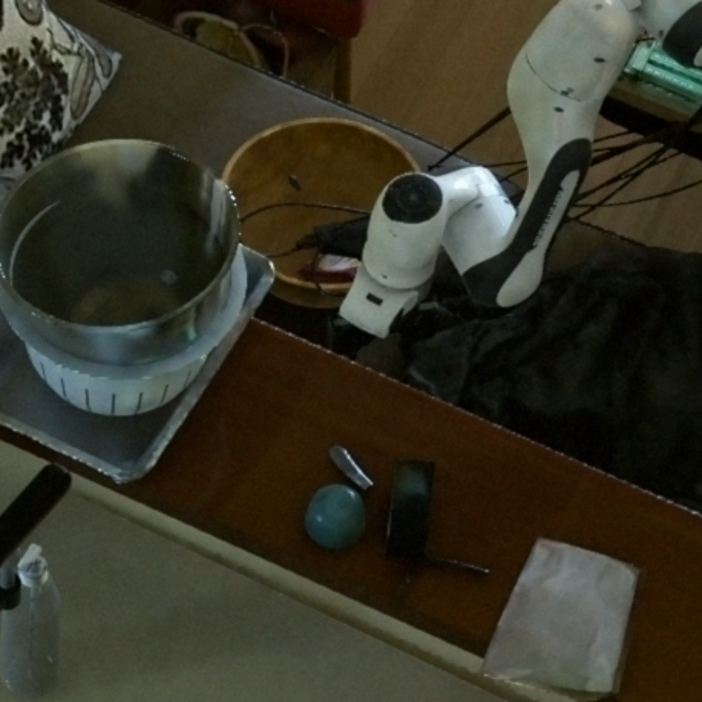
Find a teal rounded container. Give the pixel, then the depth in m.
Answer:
(325, 524), 3.473 m

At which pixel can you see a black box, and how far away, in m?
(410, 506), 3.470 m

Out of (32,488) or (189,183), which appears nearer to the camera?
(32,488)

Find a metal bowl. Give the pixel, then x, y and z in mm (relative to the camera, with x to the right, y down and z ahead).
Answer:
(167,238), at (-194, -119, 3557)

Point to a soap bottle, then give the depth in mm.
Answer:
(19, 662), 3477 mm

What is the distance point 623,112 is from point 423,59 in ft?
3.218

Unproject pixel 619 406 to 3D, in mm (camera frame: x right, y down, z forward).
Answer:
(343, 71, 4277)

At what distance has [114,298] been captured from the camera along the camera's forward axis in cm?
358.0

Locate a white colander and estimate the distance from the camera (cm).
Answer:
(121, 385), 344.3 cm

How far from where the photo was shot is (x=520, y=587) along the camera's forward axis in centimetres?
347.5

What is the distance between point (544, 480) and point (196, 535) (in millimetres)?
393

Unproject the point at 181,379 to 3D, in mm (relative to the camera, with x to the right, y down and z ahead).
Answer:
(-176, 29, 3488)

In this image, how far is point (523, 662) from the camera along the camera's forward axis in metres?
3.426

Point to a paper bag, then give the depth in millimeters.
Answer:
[543,619], 3457 millimeters

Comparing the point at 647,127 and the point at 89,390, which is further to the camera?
the point at 647,127

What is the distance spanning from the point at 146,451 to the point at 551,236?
67.2cm

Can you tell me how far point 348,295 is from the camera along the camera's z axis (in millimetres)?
4026

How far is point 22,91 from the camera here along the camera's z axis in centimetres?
442.9

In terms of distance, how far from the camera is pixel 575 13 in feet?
12.355

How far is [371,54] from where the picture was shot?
5272 mm

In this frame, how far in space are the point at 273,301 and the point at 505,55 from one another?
1015mm

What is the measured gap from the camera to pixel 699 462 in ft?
13.916
